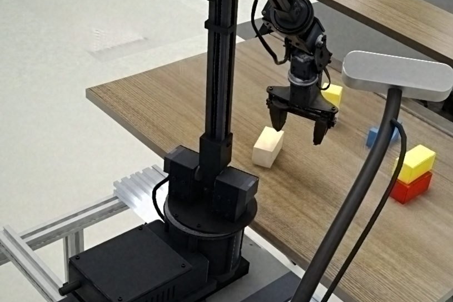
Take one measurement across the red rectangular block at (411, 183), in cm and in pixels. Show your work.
True span ≈ 6.8 cm
Edges: (391, 197), (431, 172)
Apparent span = √((431 − 391)² + (197 − 172)²) = 47 px
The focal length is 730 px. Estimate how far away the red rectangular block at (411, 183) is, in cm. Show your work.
Depth = focal length × true span ÷ apparent span = 730 × 6.8 ÷ 47 = 105.6 cm
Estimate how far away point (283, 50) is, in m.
1.364
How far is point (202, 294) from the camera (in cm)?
79.7
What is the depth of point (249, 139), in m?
1.107
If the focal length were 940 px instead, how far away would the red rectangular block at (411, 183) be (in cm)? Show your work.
Depth = focal length × true span ÷ apparent span = 940 × 6.8 ÷ 47 = 136.0 cm
